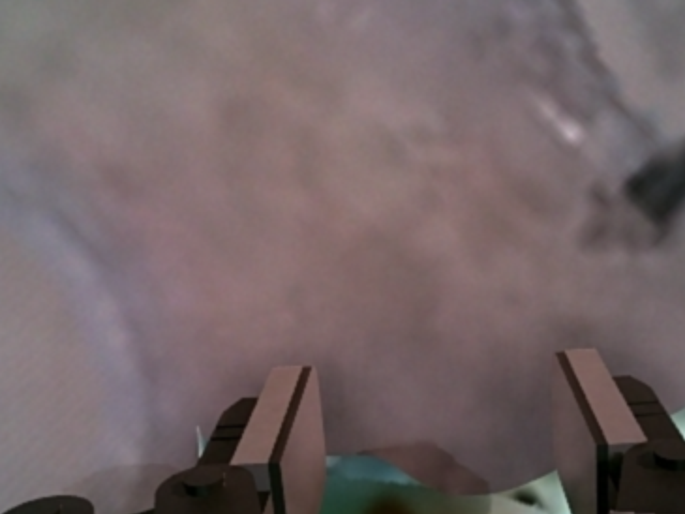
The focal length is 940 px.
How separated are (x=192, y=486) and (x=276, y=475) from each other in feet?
0.044

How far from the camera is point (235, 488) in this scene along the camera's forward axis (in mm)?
113

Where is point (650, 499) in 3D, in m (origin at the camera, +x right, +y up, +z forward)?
(0.034, -0.027, 0.101)

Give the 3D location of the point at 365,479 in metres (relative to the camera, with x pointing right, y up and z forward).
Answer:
(0.004, -0.040, 0.168)

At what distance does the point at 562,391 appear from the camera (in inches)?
5.64

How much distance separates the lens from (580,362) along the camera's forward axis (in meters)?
0.143

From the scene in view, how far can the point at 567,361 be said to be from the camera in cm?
14.4

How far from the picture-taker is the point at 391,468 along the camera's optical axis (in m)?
0.168

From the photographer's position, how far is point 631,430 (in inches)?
4.71

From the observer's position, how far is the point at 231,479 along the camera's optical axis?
11.5 cm

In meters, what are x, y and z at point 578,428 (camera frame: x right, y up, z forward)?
(0.033, -0.024, 0.129)

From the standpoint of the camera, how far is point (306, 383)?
0.146 metres

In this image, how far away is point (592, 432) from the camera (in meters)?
0.120
